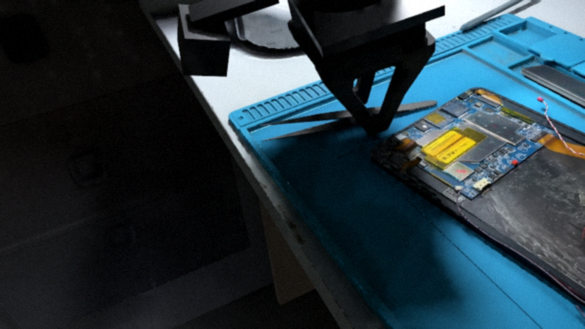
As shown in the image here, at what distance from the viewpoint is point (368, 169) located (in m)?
0.309

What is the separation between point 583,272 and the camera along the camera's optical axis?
23.4 cm

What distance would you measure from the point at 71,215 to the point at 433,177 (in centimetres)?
66.1

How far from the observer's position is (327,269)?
0.255 meters

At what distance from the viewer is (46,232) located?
0.771m

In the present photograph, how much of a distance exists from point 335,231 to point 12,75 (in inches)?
21.12

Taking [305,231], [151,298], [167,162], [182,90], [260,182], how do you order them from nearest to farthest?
[305,231], [260,182], [182,90], [167,162], [151,298]

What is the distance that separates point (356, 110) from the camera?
30.0 centimetres

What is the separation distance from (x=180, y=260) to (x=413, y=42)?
78.3cm

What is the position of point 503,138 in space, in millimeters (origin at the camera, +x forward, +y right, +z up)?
(309, 137, 17)

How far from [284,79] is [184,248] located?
24.19 inches

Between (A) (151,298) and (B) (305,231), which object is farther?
(A) (151,298)

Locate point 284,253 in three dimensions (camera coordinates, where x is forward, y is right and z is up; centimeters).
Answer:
(97.6, -1.6, -18.3)

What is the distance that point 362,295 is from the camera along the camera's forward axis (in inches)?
9.43

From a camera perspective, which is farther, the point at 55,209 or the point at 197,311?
the point at 197,311

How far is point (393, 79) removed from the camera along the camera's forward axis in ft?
0.977

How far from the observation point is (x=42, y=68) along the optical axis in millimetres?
623
